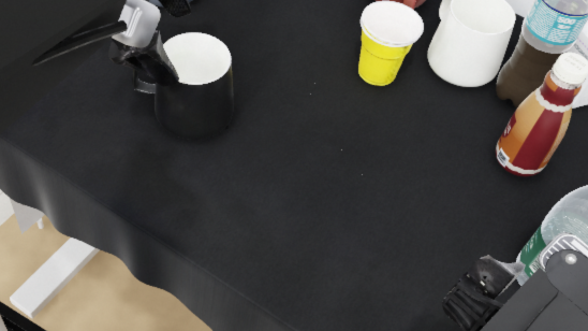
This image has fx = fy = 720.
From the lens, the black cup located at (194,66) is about 86.7 cm away.
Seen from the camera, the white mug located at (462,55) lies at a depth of 90.8 cm.
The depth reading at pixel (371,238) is 78.9 cm.
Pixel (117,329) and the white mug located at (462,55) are 93.8 cm apart.
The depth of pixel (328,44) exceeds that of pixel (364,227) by 17.2 cm.
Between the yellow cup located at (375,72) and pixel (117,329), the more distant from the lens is pixel (117,329).
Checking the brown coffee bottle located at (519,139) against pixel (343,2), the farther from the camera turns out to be pixel (343,2).
